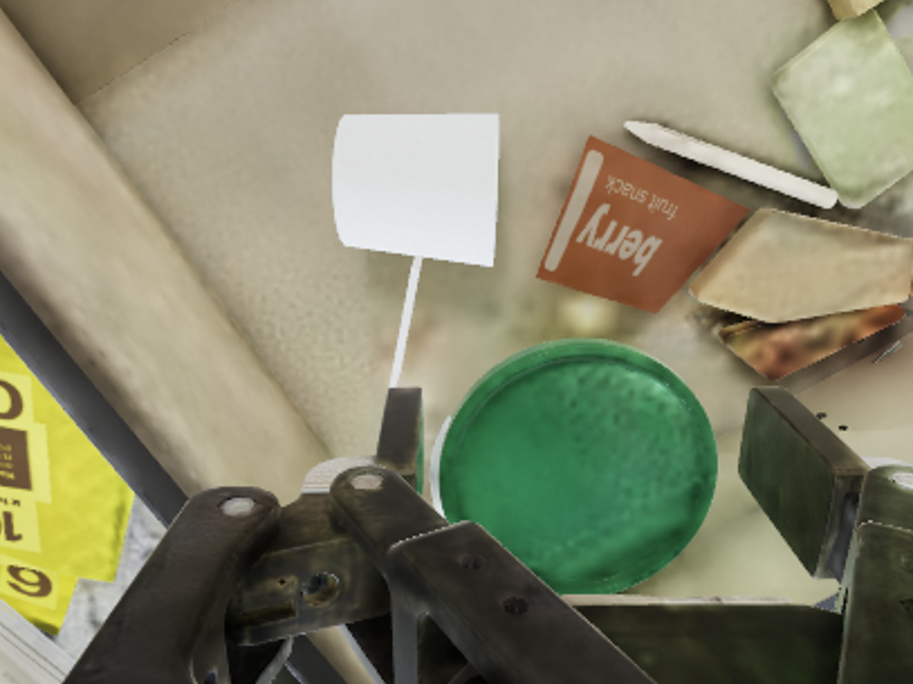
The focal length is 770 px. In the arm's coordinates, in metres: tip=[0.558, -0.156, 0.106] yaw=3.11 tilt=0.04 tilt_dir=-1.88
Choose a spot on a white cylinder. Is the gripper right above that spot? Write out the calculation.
White cylinder: at (440, 164)
Where the gripper would land: (514, 283)
Gap right in the image ≈ -0.029 m
Gap up in the image ≈ 0.047 m
Image right, in the arm's axes = (cos(yaw), sin(yaw)) = (cos(3.11), sin(3.11)) = (-1.000, 0.032)
Image up, in the arm's axes = (-sin(yaw), cos(yaw)) = (-0.032, -1.000)
Move = gap right × image right + gap up × image up = -0.029 × (-1.000, 0.032) + 0.047 × (-0.032, -1.000) = (0.027, -0.048) m
New position = tip + move = (0.558, -0.156) + (0.027, -0.048) = (0.585, -0.204) m
Distance to move = √(0.027² + (-0.048)²) = 0.055 m
Lined up (within 0.02 m)? 0.055 ≥ 0.02, so no
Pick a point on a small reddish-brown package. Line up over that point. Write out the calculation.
Small reddish-brown package: at (602, 238)
Where the gripper would land: (514, 283)
Gap right in the image ≈ 0.031 m
Gap up in the image ≈ 0.018 m
Image right, in the arm's axes = (cos(yaw), sin(yaw)) = (cos(3.11), sin(3.11)) = (-1.000, 0.032)
Image up, in the arm's axes = (-sin(yaw), cos(yaw)) = (-0.032, -1.000)
Move = gap right × image right + gap up × image up = 0.031 × (-1.000, 0.032) + 0.018 × (-0.032, -1.000) = (-0.032, -0.017) m
New position = tip + move = (0.558, -0.156) + (-0.032, -0.017) = (0.526, -0.173) m
Distance to move = √((-0.032)² + (-0.017)²) = 0.036 m
Lined up to begin with (within 0.02 m)? 0.036 ≥ 0.02, so no
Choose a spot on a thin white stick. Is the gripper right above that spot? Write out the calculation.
Thin white stick: at (797, 187)
Where the gripper would land: (514, 283)
Gap right in the image ≈ 0.099 m
Gap up in the image ≈ 0.037 m
Image right, in the arm's axes = (cos(yaw), sin(yaw)) = (cos(3.11), sin(3.11)) = (-1.000, 0.032)
Image up, in the arm's axes = (-sin(yaw), cos(yaw)) = (-0.032, -1.000)
Move = gap right × image right + gap up × image up = 0.099 × (-1.000, 0.032) + 0.037 × (-0.032, -1.000) = (-0.100, -0.034) m
New position = tip + move = (0.558, -0.156) + (-0.100, -0.034) = (0.458, -0.190) m
Distance to move = √((-0.100)² + (-0.034)²) = 0.106 m
Lined up (within 0.02 m)? 0.106 ≥ 0.02, so no
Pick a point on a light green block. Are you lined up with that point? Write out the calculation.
Light green block: at (875, 140)
Where the gripper would land: (514, 283)
Gap right in the image ≈ 0.123 m
Gap up in the image ≈ 0.053 m
Image right, in the arm's axes = (cos(yaw), sin(yaw)) = (cos(3.11), sin(3.11)) = (-1.000, 0.032)
Image up, in the arm's axes = (-sin(yaw), cos(yaw)) = (-0.032, -1.000)
Move = gap right × image right + gap up × image up = 0.123 × (-1.000, 0.032) + 0.053 × (-0.032, -1.000) = (-0.125, -0.049) m
New position = tip + move = (0.558, -0.156) + (-0.125, -0.049) = (0.433, -0.205) m
Distance to move = √((-0.125)² + (-0.049)²) = 0.134 m
Lined up (within 0.02 m)? 0.134 ≥ 0.02, so no
